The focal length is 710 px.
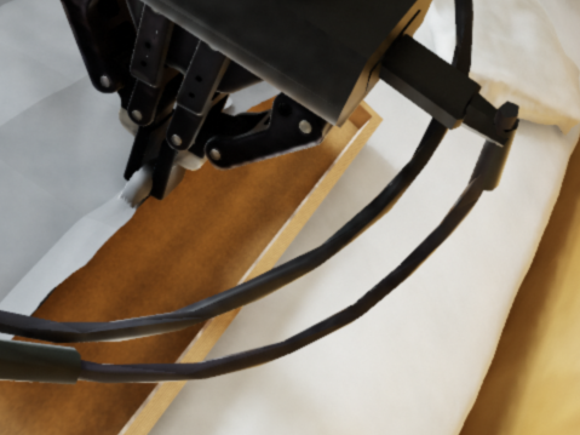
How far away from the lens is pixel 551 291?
657 mm

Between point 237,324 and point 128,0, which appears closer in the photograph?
point 128,0

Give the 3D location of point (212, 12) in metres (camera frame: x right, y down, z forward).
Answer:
(-0.016, -0.044, 0.150)

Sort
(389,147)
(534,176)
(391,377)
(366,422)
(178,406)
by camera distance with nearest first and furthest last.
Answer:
(178,406)
(366,422)
(391,377)
(389,147)
(534,176)

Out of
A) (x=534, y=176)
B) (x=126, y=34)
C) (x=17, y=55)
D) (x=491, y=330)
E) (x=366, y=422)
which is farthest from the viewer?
(x=534, y=176)

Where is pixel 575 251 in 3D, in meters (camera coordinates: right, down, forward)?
(0.282, 0.034, 0.689)

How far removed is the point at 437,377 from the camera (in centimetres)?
45.7

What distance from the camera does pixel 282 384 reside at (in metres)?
0.382

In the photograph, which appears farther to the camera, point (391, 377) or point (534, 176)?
point (534, 176)

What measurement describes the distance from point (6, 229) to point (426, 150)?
7.30 inches

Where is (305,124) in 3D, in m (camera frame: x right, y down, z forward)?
(0.006, -0.035, 0.265)

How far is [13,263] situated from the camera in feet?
0.954

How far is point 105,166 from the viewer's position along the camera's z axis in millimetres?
338

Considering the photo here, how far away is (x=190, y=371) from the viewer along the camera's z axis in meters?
0.179

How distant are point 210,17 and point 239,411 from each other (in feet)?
0.829

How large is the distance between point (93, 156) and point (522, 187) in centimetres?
45.1

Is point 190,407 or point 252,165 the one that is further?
point 252,165

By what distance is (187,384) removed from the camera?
0.356m

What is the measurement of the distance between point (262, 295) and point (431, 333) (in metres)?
0.304

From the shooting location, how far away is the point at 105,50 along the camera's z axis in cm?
29.2

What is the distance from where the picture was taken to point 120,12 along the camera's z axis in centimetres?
29.7

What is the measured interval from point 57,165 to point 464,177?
0.377 meters

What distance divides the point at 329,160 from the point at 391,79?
13.48 inches
